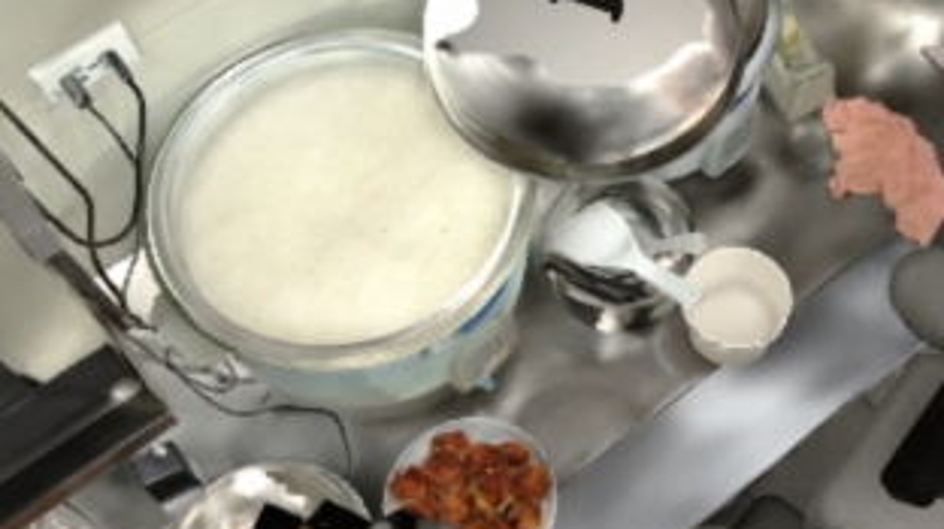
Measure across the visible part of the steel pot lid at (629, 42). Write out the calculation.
True span ≈ 38.8 cm
Edges: (423, 42), (743, 42)
Span in the image = 743 - 423 = 320 px
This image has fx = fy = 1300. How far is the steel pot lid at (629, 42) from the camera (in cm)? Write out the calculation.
Distance = focal length · true span / span in the image = 1300 · 38.8 / 320 = 157.6 cm
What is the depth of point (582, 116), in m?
1.52
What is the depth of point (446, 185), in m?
1.57
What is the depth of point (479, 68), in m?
1.55
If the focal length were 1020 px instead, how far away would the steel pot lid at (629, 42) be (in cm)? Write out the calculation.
Distance = focal length · true span / span in the image = 1020 · 38.8 / 320 = 123.7 cm
